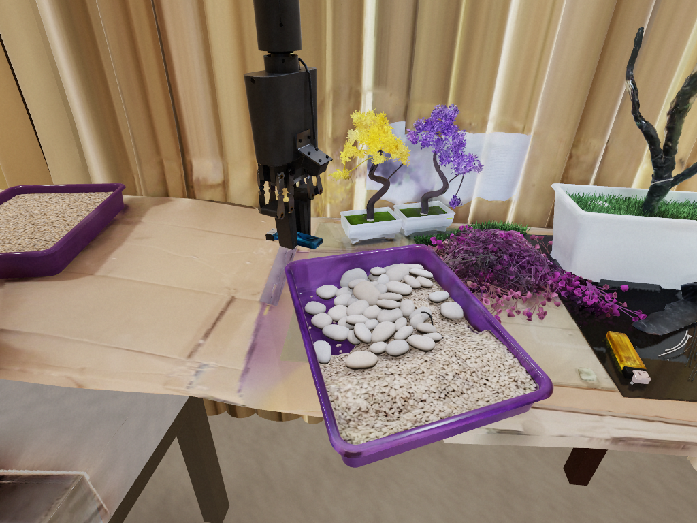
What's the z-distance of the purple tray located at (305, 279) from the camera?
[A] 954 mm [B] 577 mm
B
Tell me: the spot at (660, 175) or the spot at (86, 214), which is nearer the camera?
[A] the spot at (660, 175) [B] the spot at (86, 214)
A
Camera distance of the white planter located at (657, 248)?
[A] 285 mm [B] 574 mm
B
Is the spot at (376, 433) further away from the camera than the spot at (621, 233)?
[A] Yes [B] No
B
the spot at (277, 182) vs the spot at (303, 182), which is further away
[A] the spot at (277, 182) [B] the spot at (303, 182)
B
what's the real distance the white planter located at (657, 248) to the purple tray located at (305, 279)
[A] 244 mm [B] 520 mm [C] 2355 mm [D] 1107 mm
B
